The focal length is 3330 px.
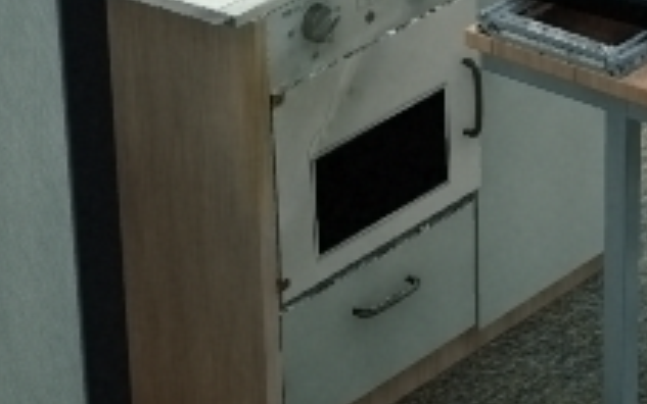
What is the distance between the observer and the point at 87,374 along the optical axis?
264.1cm

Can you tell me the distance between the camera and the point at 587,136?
3575 mm

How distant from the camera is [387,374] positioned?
3.399 meters

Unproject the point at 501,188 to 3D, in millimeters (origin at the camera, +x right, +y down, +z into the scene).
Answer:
(185, -14, 3471)

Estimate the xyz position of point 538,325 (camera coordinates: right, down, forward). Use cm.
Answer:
(23.1, 13.4, 358.4)

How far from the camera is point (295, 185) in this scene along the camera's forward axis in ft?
10.454

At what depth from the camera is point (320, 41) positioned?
3137mm

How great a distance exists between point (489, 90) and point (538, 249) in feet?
0.769

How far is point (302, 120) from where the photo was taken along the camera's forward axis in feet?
10.388

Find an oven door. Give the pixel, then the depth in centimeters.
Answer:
(403, 117), 329.1 centimeters

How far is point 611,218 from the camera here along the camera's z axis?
2.997 metres

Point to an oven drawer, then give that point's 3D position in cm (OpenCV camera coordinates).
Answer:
[363,310], at (4.0, 10.8, 331.3)

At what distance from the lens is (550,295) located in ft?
11.897
